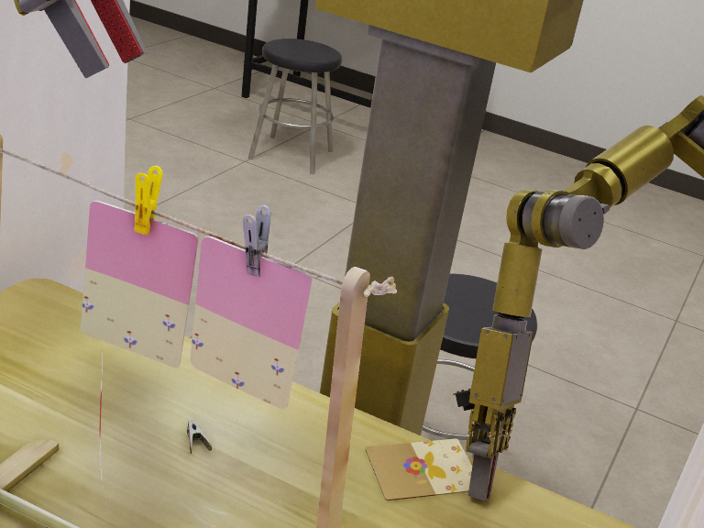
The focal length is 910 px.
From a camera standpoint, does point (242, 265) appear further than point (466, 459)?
No

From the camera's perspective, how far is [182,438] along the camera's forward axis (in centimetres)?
117.8

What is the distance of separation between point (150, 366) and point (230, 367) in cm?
55.4

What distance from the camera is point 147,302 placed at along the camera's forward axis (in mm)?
789

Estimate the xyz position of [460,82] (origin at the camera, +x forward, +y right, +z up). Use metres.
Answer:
(1.118, 0.134, 0.225)

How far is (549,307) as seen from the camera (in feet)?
10.02

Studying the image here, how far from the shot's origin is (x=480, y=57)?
1070mm

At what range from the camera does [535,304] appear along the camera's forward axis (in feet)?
10.03

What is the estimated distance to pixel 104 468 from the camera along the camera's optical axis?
3.656 ft

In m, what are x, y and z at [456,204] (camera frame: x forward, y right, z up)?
(1.265, 0.146, 0.083)

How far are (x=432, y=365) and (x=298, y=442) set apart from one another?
1.010 feet

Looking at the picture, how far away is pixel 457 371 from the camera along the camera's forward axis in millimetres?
2661

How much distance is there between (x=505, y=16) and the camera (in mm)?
1036

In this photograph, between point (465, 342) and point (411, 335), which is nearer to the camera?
point (411, 335)

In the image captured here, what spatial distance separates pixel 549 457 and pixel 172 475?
4.859 feet

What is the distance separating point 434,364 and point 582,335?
1.61 metres

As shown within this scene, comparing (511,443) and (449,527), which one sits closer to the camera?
(449,527)
